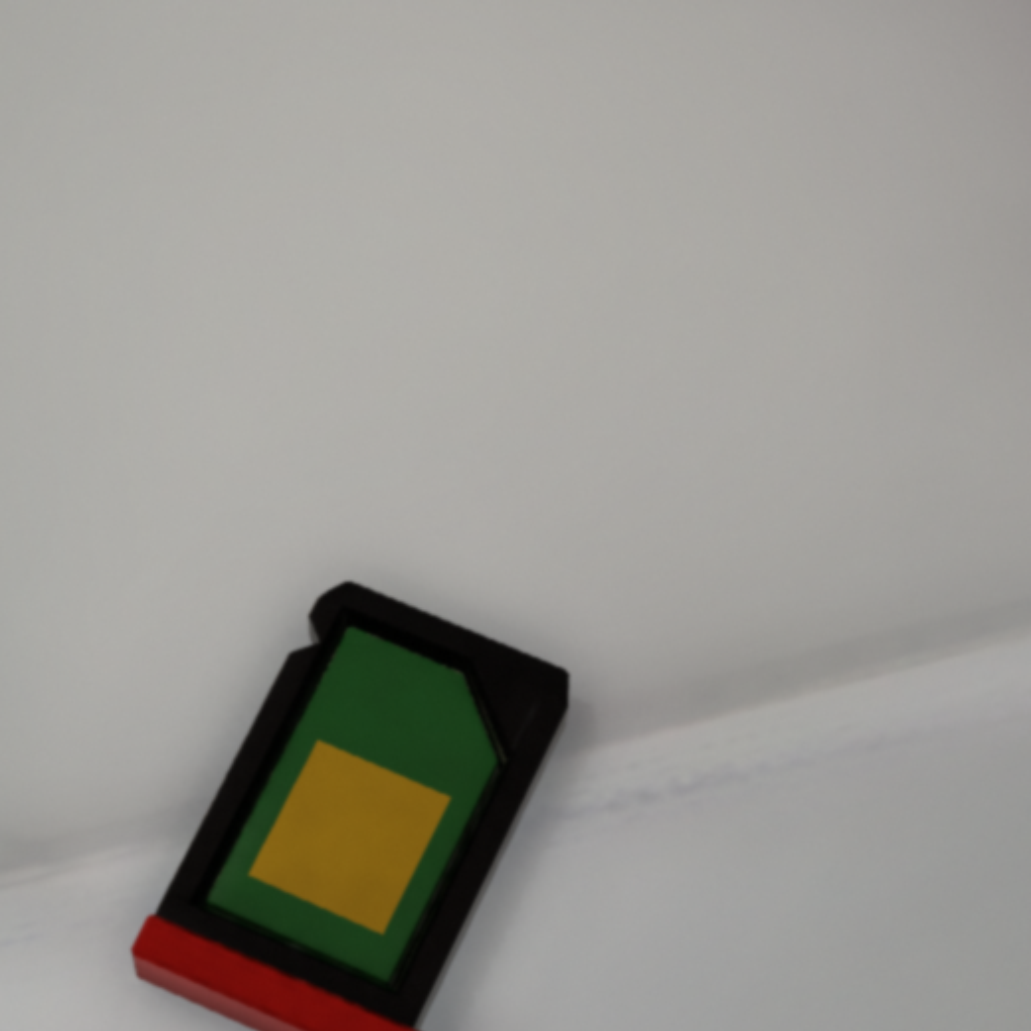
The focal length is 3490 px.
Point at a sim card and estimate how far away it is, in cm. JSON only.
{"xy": [361, 768], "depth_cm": 26.1}
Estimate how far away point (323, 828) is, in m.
0.260
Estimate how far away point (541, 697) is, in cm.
26.2
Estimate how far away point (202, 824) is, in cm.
26.0
